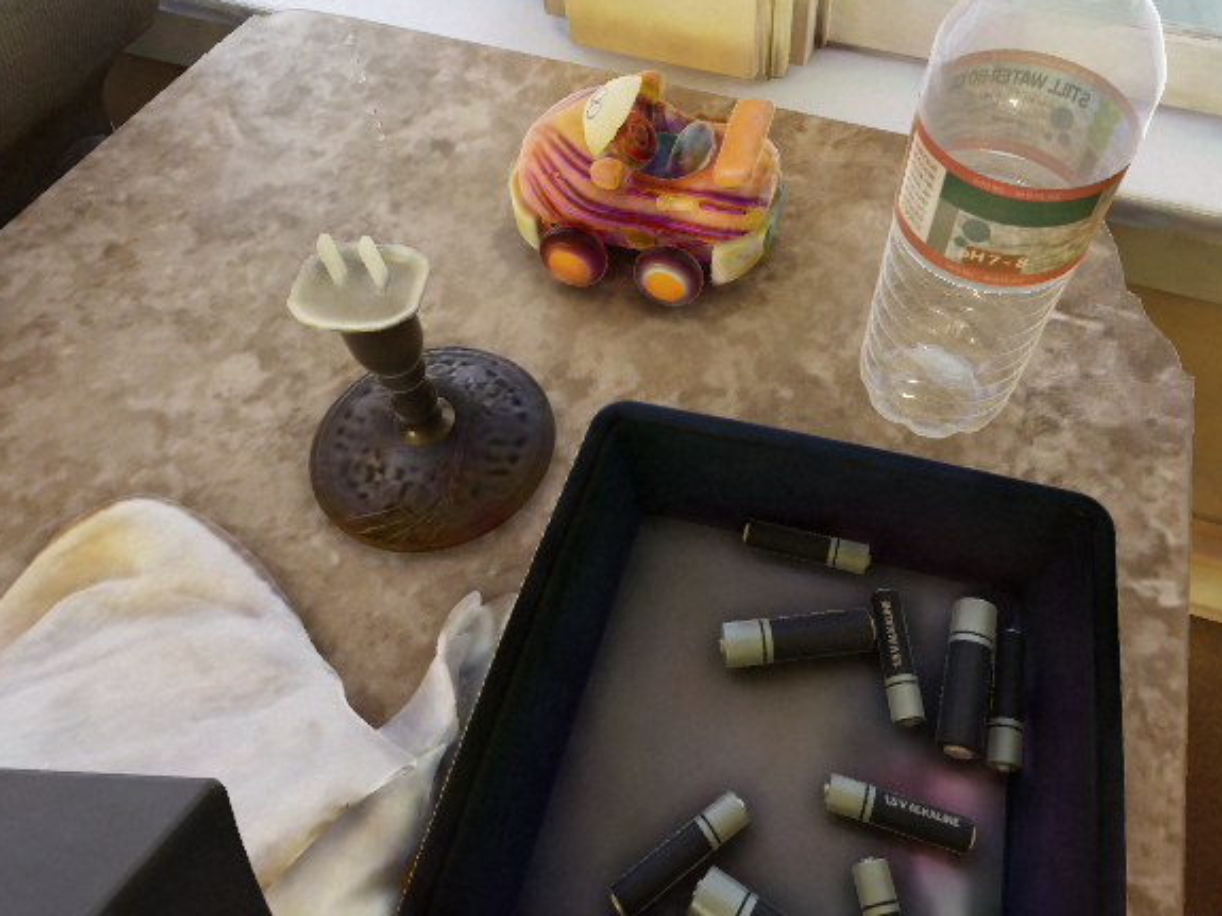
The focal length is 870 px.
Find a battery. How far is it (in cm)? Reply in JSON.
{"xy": [757, 634], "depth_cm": 28.0}
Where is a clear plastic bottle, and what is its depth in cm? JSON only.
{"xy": [993, 247], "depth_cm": 25.7}
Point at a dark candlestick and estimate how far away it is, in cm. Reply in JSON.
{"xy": [472, 438], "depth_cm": 32.9}
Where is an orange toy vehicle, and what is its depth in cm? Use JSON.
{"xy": [687, 194], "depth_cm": 36.1}
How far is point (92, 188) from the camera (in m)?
0.423
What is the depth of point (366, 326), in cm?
25.9
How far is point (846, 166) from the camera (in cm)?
44.3
